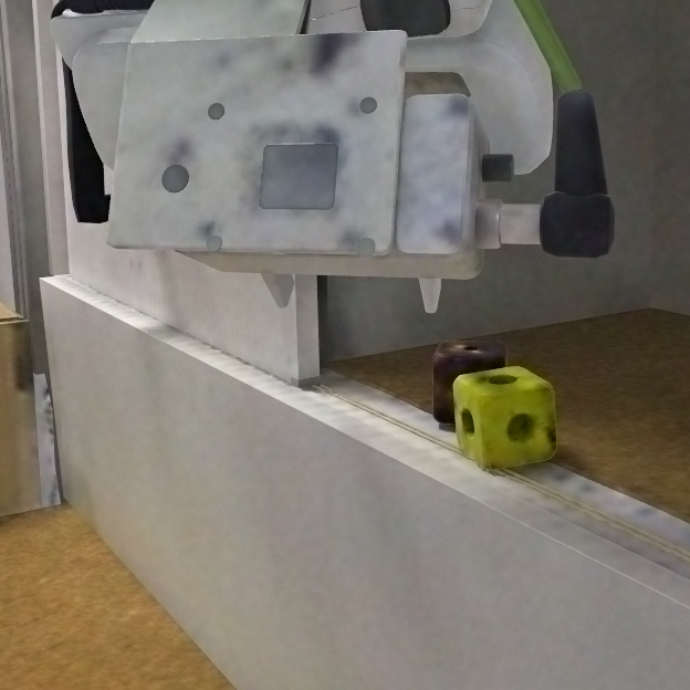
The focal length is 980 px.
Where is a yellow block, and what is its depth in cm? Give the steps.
Location: (489, 429)
Edge pixels: (455, 421), (554, 414)
Apparent size = sqrt((554 - 455)^2 + (421 - 414)^2) = 99 px
Actual size ≈ 4.8 cm
Distance from the camera = focal length * actual size / apparent size = 980 * 4.8 / 99 = 47.5 cm
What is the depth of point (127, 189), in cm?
29.4
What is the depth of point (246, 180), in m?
0.283
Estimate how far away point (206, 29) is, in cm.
30.0
